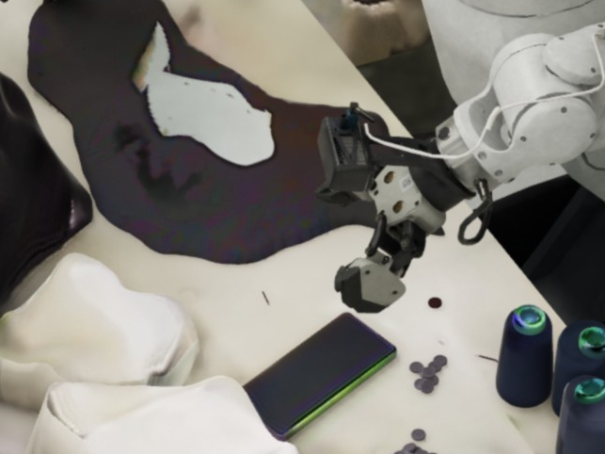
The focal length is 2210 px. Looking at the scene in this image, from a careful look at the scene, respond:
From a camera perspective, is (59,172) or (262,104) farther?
(262,104)

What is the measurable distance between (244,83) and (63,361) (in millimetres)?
507

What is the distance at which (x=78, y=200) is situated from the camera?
2.404 metres

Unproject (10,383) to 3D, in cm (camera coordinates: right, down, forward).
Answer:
(-29.1, 15.6, 220.0)

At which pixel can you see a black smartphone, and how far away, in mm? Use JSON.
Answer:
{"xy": [294, 402], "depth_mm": 2202}

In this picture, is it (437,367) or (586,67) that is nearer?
(586,67)

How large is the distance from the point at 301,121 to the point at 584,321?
497 mm

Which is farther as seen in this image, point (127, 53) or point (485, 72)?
point (127, 53)

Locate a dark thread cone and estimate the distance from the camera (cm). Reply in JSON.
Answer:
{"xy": [525, 378], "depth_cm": 217.1}

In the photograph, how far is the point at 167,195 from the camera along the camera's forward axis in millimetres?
2423

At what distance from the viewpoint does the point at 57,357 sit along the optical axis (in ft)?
7.163

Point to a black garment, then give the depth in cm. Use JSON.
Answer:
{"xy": [197, 170], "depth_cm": 244.9}

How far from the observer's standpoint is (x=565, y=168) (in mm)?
2452

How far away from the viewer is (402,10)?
3195 millimetres

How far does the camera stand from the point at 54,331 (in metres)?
2.222

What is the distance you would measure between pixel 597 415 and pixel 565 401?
0.035 metres

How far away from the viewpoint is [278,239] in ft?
7.786

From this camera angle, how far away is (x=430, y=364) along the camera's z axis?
7.361ft

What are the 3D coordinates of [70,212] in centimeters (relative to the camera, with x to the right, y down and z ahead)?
(-25.1, -1.6, 239.1)

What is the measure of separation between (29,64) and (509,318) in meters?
0.722
